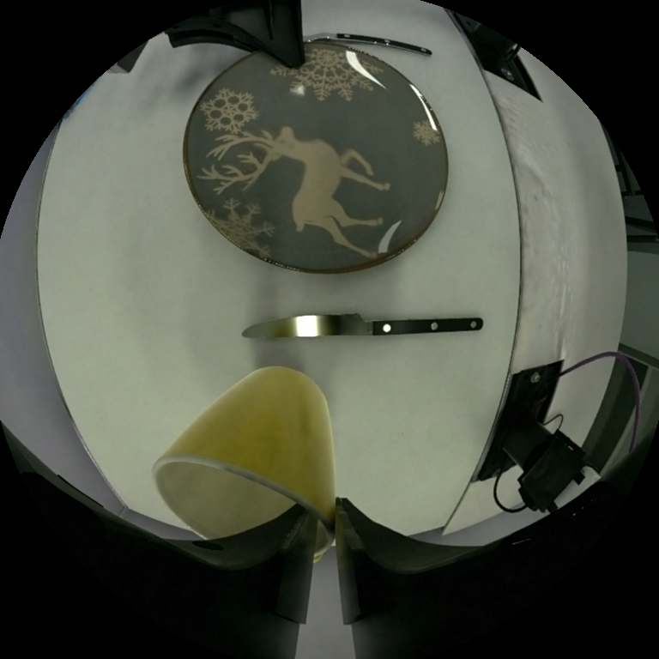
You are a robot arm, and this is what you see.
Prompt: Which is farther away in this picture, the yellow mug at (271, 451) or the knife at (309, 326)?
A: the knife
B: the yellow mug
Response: A: the knife

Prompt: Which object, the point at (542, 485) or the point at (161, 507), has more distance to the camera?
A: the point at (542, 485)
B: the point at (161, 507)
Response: B: the point at (161, 507)

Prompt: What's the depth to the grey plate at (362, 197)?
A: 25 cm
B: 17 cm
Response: B: 17 cm

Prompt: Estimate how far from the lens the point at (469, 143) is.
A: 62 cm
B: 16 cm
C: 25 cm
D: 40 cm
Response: B: 16 cm

